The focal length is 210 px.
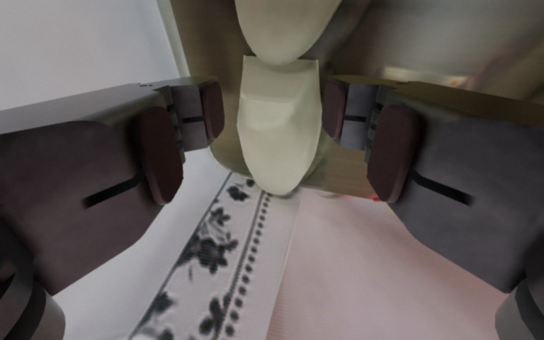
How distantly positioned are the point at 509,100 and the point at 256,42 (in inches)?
4.88

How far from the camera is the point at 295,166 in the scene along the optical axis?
18.9 cm

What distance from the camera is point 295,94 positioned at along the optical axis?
0.449ft

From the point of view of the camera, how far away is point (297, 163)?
18.7 cm

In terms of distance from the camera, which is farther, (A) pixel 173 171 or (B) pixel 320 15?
(B) pixel 320 15

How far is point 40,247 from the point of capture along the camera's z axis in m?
0.043

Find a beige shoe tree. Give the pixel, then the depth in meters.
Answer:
[290,142], 0.160 meters

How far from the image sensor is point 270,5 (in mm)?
114

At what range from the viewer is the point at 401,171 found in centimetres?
6.0

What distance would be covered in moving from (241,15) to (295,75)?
48 millimetres

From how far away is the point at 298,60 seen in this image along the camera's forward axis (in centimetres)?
15.5

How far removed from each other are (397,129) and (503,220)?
1.22 inches

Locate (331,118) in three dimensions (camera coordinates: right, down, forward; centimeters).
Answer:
(3.4, -3.0, 12.3)

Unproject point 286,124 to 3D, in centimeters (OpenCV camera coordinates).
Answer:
(1.0, -3.1, 14.5)

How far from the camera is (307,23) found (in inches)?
4.74

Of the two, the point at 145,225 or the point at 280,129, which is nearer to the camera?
the point at 145,225

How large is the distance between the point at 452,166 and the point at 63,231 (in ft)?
0.288

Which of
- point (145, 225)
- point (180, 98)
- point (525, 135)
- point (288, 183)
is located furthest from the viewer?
point (288, 183)
